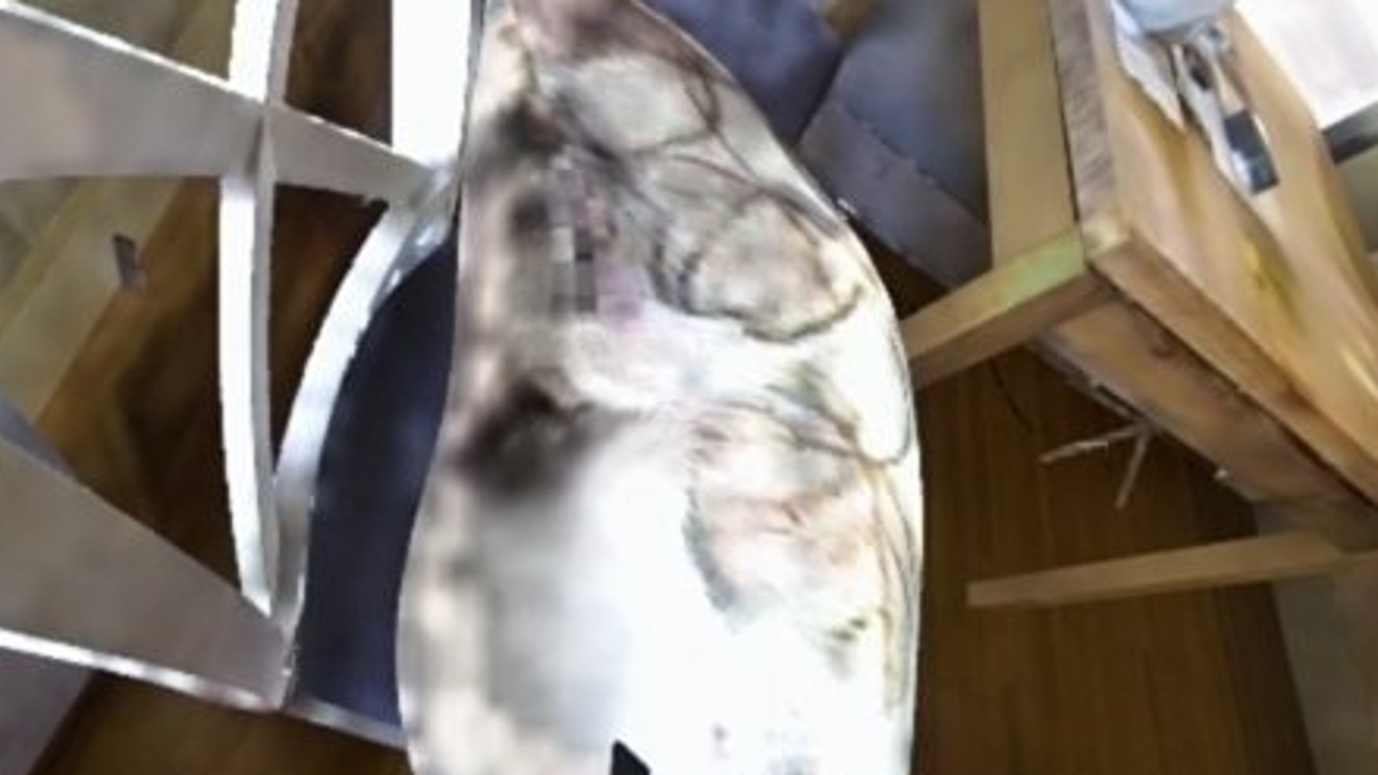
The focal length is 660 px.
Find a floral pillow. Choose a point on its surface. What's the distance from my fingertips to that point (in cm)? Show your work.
Where the fingertips would meet: at (720, 766), depth ≈ 12.3 cm
Floral pillow: at (594, 572), depth ≈ 13.6 cm
Ahead = object depth - fingertip depth = 13.6 - 12.3 = 1.3 cm
Right of the fingertips ≈ -2.5 cm
Down from the fingertips ≈ -3.3 cm
Straight-line distance = √(ahead² + right² + down²) = √(1.3² + (-2.5)² + (-3.3)²) = 4.3 cm
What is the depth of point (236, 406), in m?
0.259
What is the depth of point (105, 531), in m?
0.128
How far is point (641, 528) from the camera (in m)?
0.135
